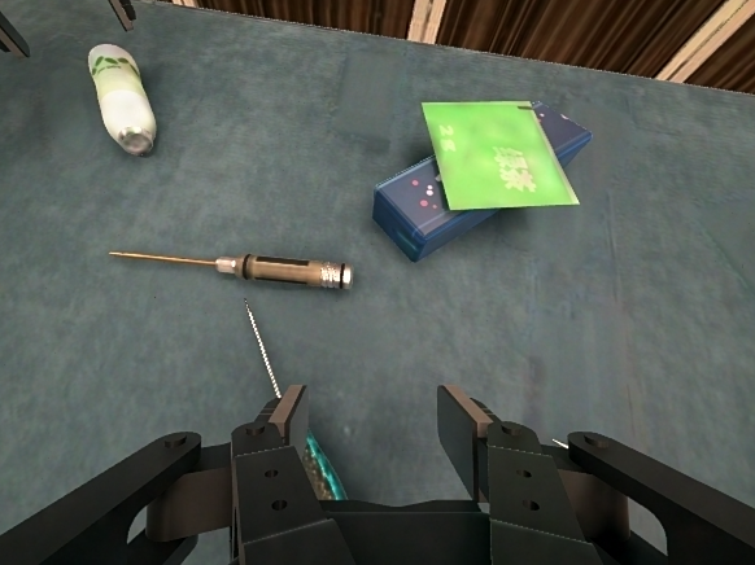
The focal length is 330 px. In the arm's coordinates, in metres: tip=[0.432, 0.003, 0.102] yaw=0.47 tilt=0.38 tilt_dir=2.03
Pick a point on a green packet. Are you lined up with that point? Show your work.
Green packet: pixel (493, 171)
Where the gripper would land: (365, 414)
Offset right in the image ~ 0.087 m
Offset up in the image ~ 0.144 m
Image right, in the arm's axes = (cos(yaw), sin(yaw)) = (cos(0.47), sin(0.47)) = (0.892, 0.453)
Image up, in the arm's axes = (-sin(yaw), cos(yaw)) = (-0.453, 0.892)
Move = offset right * image right + offset up * image up = 0.087 * (0.892, 0.453) + 0.144 * (-0.453, 0.892) = (0.012, 0.168) m
New position = tip + move = (0.432, 0.003) + (0.012, 0.168) = (0.444, 0.171) m
Length of the move = sqrt(0.012**2 + 0.168**2) = 0.168 m
Lined up (within 0.02 m)? 0.168 >= 0.02, so no
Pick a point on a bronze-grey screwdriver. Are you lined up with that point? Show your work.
Bronze-grey screwdriver: pixel (293, 272)
Where the gripper would land: (365, 414)
Offset right in the image ~ -0.046 m
Offset up in the image ~ 0.084 m
Image right, in the arm's axes = (cos(yaw), sin(yaw)) = (cos(0.47), sin(0.47)) = (0.892, 0.453)
Image up, in the arm's axes = (-sin(yaw), cos(yaw)) = (-0.453, 0.892)
Move = offset right * image right + offset up * image up = -0.046 * (0.892, 0.453) + 0.084 * (-0.453, 0.892) = (-0.079, 0.054) m
New position = tip + move = (0.432, 0.003) + (-0.079, 0.054) = (0.353, 0.057) m
Length of the move = sqrt((-0.079)**2 + 0.054**2) = 0.096 m
Lined up (within 0.02 m)? 0.096 >= 0.02, so no
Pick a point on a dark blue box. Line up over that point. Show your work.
Dark blue box: pixel (387, 223)
Where the gripper would land: (365, 414)
Offset right in the image ~ 0.017 m
Offset up in the image ~ 0.122 m
Image right, in the arm's axes = (cos(yaw), sin(yaw)) = (cos(0.47), sin(0.47)) = (0.892, 0.453)
Image up, in the arm's axes = (-sin(yaw), cos(yaw)) = (-0.453, 0.892)
Move = offset right * image right + offset up * image up = 0.017 * (0.892, 0.453) + 0.122 * (-0.453, 0.892) = (-0.040, 0.117) m
New position = tip + move = (0.432, 0.003) + (-0.040, 0.117) = (0.392, 0.120) m
Length of the move = sqrt((-0.040)**2 + 0.117**2) = 0.124 m
Lined up before moving (within 0.02 m)? 0.124 >= 0.02, so no
